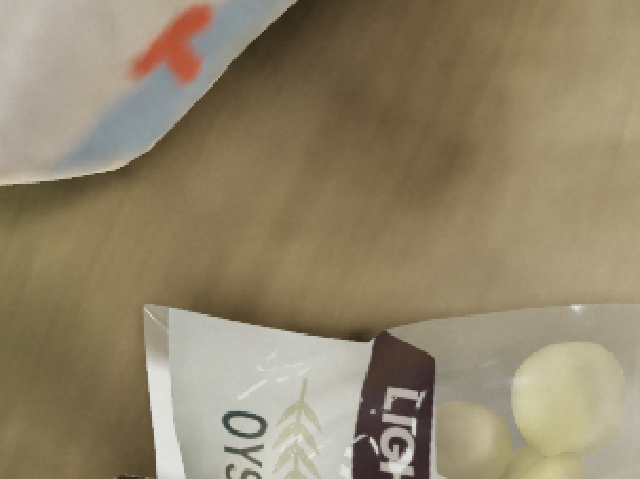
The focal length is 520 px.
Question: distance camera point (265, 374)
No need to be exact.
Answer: around 3 inches

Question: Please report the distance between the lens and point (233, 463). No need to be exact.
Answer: around 3 inches

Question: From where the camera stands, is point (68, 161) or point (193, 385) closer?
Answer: point (68, 161)

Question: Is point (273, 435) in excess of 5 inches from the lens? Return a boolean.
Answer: false

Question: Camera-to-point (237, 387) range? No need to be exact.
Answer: around 3 inches

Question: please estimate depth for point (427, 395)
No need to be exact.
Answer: around 3 inches

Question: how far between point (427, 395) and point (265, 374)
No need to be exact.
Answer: around 1 inch

